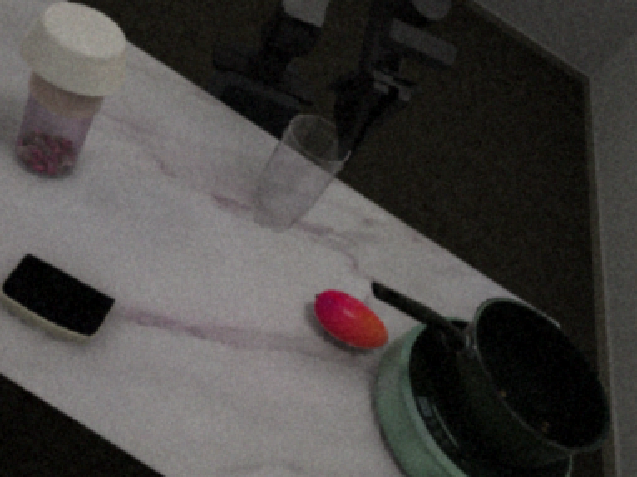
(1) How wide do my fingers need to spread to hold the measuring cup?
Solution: The estimated width of the measuring cup is 8.1 centimeters.
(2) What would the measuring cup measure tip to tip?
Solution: Based on the photo, the length of the measuring cup is estimated at 17.0 centimeters.
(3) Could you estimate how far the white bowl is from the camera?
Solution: The camera's distance to the white bowl comes out to 77.0 centimeters.
